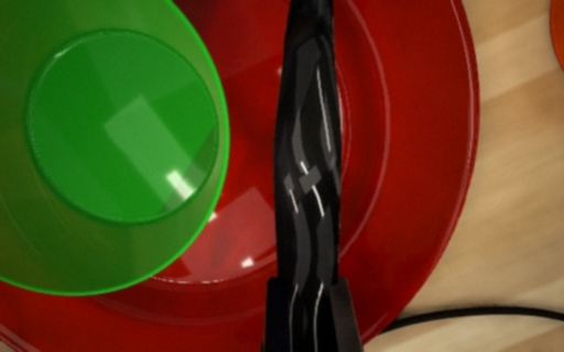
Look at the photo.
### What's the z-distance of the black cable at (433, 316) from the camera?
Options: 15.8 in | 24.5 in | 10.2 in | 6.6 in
6.6 in

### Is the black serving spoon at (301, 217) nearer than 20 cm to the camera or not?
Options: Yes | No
Yes

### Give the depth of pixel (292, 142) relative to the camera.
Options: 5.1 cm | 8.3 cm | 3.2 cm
8.3 cm

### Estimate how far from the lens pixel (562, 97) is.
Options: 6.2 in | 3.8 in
6.2 in

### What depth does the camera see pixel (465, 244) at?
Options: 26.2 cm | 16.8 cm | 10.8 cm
16.8 cm

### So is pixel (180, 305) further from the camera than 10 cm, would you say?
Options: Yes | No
Yes

